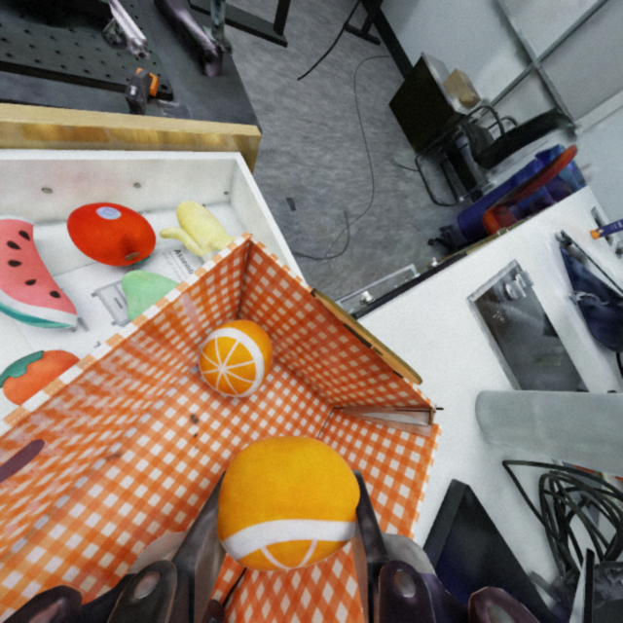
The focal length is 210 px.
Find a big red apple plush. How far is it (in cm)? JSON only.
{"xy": [115, 225], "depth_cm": 24.8}
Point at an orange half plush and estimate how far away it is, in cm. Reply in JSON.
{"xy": [283, 481], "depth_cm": 7.0}
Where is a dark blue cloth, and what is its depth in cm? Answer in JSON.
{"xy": [604, 324], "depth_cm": 62.7}
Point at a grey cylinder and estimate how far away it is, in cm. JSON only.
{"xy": [572, 440], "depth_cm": 22.8}
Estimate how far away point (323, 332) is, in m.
0.144
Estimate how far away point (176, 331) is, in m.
0.118
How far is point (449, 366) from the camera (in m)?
0.320
